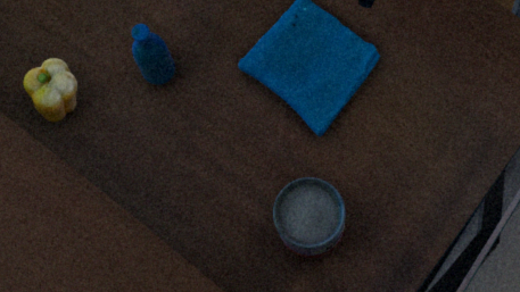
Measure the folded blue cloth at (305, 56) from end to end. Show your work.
Actual span ≈ 10.8 cm
Endpoints: (271, 27), (352, 96)
Span in pixels = √((352 − 271)² + (96 − 27)²) = 106 px
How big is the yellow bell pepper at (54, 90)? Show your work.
Actual span ≈ 5.5 cm
Endpoints: (39, 67), (68, 112)
Span in pixels = √((68 − 39)² + (112 − 67)²) = 54 px
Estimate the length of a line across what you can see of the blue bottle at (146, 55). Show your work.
Actual span ≈ 3.4 cm
Endpoints: (135, 61), (167, 46)
Span in pixels = √((167 − 135)² + (61 − 46)²) = 35 px
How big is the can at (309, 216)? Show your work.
Actual span ≈ 7.7 cm
Endpoints: (309, 177), (309, 257)
Span in pixels = 257 − 177 = 80 px
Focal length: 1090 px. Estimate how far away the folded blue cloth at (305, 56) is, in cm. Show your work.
Depth = focal length × actual span / span in pixels = 1090 × 10.8 / 106 = 111.1 cm
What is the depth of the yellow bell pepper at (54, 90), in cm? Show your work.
Depth = focal length × actual span / span in pixels = 1090 × 5.5 / 54 = 111.0 cm
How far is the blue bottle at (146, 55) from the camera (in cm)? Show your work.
Depth = focal length × actual span / span in pixels = 1090 × 3.4 / 35 = 105.9 cm
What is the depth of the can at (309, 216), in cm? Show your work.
Depth = focal length × actual span / span in pixels = 1090 × 7.7 / 80 = 104.9 cm
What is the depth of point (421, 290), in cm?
120.6
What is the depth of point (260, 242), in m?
1.05
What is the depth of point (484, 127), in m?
1.07
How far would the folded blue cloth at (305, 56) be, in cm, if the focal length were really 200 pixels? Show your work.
Depth = focal length × actual span / span in pixels = 200 × 10.8 / 106 = 20.4 cm
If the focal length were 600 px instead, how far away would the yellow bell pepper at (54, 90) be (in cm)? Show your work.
Depth = focal length × actual span / span in pixels = 600 × 5.5 / 54 = 61.1 cm
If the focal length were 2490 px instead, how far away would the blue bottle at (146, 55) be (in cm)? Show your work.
Depth = focal length × actual span / span in pixels = 2490 × 3.4 / 35 = 241.9 cm
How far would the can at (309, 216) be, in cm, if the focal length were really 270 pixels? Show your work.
Depth = focal length × actual span / span in pixels = 270 × 7.7 / 80 = 26.0 cm
